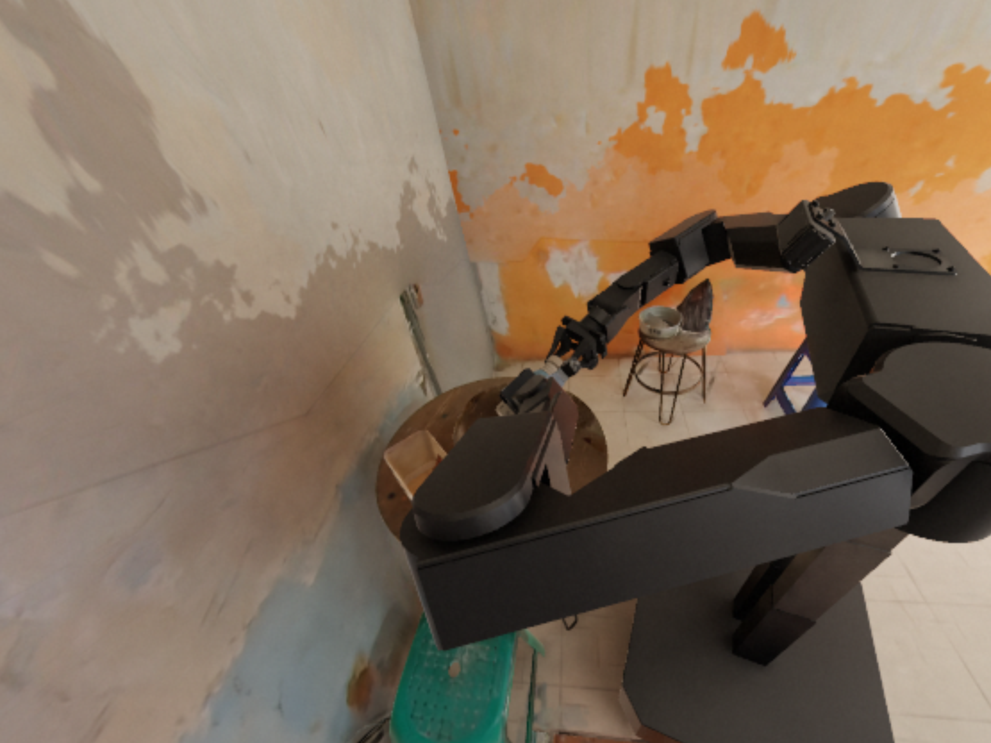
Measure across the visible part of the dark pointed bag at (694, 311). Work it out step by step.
Physical size ≈ 20.3 cm
Opposite edges: (694, 287), (694, 332)
Apparent size = 332 - 287 = 45 px
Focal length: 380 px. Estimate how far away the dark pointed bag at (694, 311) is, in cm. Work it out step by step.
Depth = focal length × physical size / apparent size = 380 × 20.3 / 45 = 171.4 cm
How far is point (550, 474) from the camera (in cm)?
31.3
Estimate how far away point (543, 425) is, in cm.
33.4
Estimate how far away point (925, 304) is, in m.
0.342
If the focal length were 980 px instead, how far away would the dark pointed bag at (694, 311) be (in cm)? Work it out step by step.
Depth = focal length × physical size / apparent size = 980 × 20.3 / 45 = 442.1 cm
